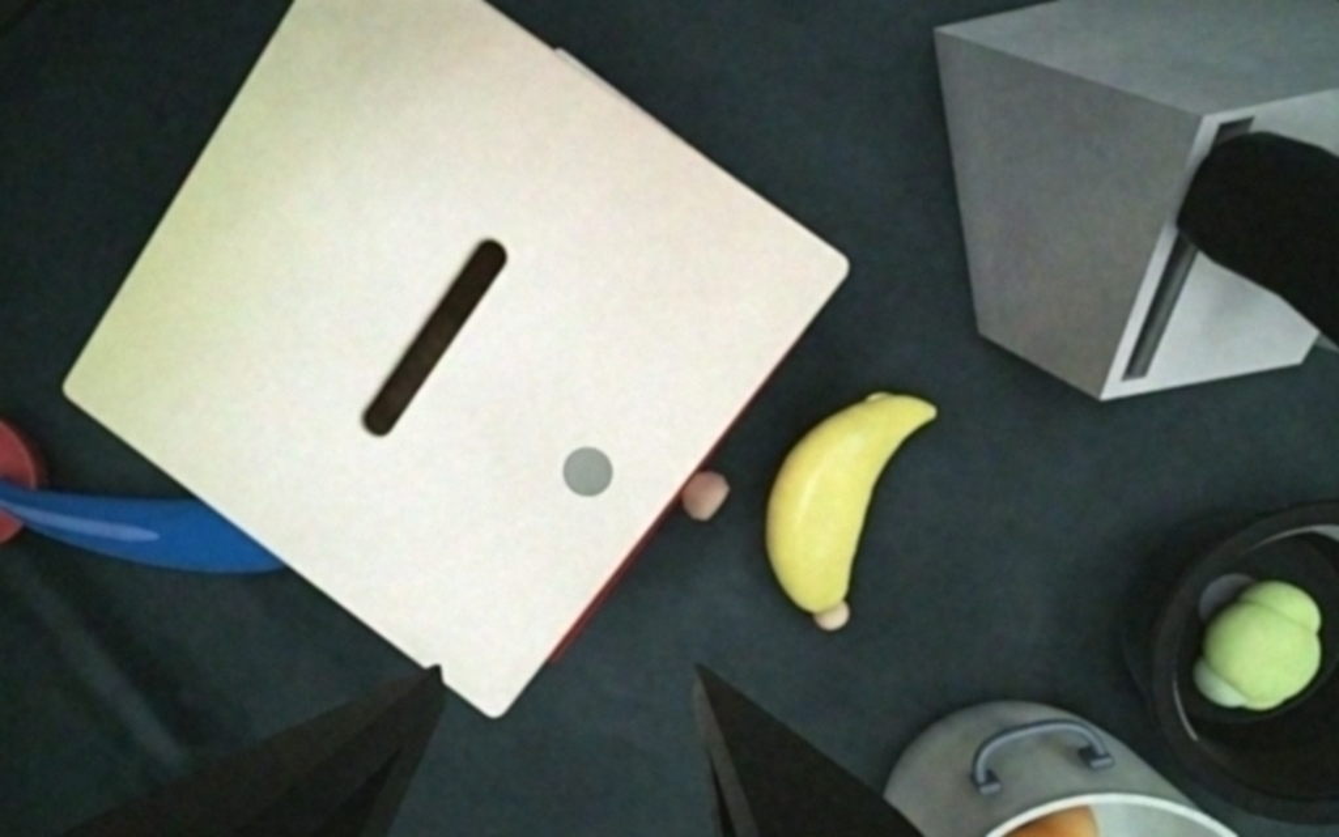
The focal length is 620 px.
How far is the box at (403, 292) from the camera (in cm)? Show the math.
Actual size: about 17.0 cm
Endpoints: (206, 148), (708, 516)
Size in the image = sqrt((708 - 206)^2 + (516 - 148)^2) = 622 px
Distance = focal length * actual size / size in the image = 620 * 17.0 / 622 = 16.9 cm
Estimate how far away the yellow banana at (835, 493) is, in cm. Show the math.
Actual size: about 8.0 cm
Endpoints: (791, 596), (878, 393)
Size in the image = sqrt((878 - 791)^2 + (596 - 393)^2) = 221 px
Distance = focal length * actual size / size in the image = 620 * 8.0 / 221 = 22.4 cm
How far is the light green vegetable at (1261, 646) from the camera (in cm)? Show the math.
Actual size: about 4.6 cm
Endpoints: (1241, 704), (1285, 584)
Size in the image = sqrt((1285 - 1241)^2 + (704 - 584)^2) = 128 px
Distance = focal length * actual size / size in the image = 620 * 4.6 / 128 = 22.3 cm
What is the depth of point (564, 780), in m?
0.260
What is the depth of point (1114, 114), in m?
0.145
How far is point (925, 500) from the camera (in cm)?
24.2
